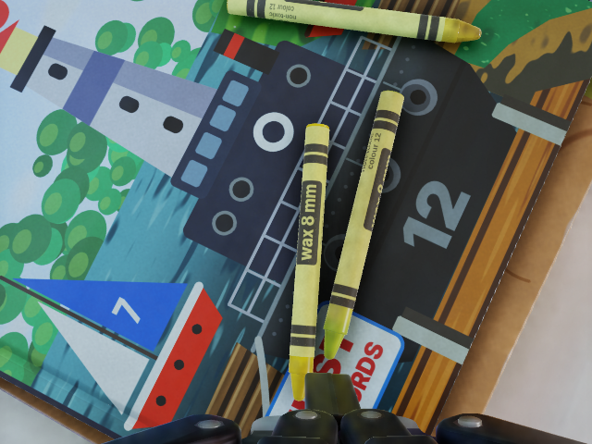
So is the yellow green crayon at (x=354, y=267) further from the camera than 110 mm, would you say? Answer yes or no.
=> Yes.
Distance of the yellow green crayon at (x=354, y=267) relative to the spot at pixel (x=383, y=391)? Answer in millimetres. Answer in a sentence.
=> I get 41 mm.
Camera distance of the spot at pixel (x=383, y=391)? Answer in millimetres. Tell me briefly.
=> Estimated at 217 mm.
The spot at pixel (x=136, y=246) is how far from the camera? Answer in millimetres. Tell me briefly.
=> Around 231 mm.
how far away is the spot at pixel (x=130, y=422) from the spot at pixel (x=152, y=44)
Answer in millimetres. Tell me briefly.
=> ~132 mm
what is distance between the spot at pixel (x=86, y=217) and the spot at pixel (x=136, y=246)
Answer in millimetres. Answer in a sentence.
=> They're about 21 mm apart.
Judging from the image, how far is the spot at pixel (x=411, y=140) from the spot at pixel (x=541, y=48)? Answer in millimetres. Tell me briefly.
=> approx 55 mm
